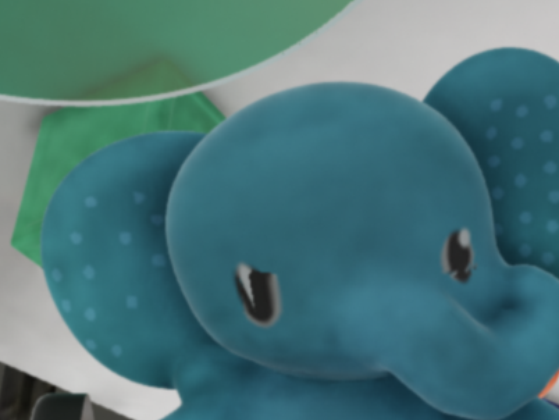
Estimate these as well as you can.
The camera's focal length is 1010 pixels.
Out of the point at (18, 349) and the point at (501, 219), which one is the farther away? point at (18, 349)
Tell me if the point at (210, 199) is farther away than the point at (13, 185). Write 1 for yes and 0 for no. 0
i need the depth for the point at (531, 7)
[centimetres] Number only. 30.1
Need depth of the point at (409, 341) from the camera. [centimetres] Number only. 11.1
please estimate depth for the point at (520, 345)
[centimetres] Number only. 11.6
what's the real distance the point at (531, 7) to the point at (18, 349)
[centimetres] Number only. 29.0
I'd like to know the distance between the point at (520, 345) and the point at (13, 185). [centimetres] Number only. 29.0
